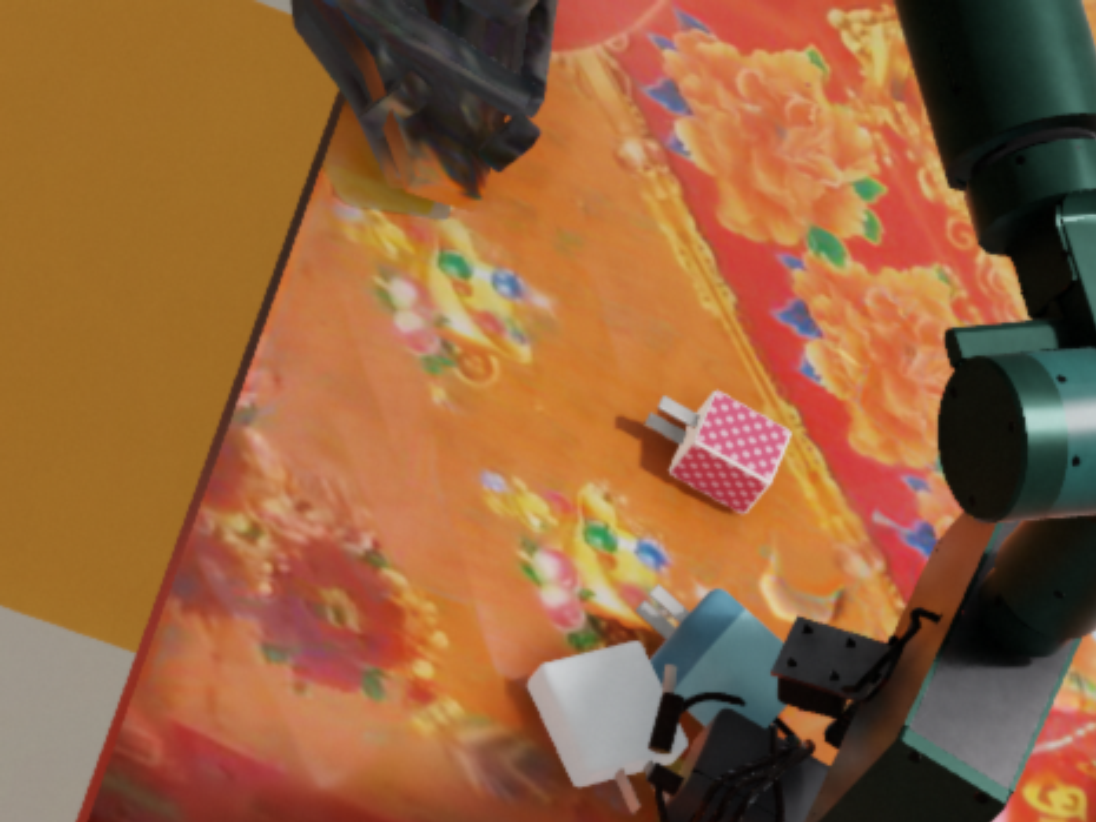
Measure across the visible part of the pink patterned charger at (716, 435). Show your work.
Real size ≈ 3.6 cm
Opposite edges: (689, 485), (736, 400)
Apparent size = √((736 - 689)² + (485 - 400)²) = 97 px
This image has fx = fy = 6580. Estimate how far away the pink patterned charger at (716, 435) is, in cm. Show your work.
Distance from the camera = focal length · real size / apparent size = 6580 · 3.6 / 97 = 244.2 cm
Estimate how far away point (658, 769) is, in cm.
236.6
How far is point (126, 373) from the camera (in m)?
2.788
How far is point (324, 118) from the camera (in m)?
2.899
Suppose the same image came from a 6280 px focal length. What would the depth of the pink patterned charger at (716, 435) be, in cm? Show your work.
Distance from the camera = focal length · real size / apparent size = 6280 · 3.6 / 97 = 233.1 cm
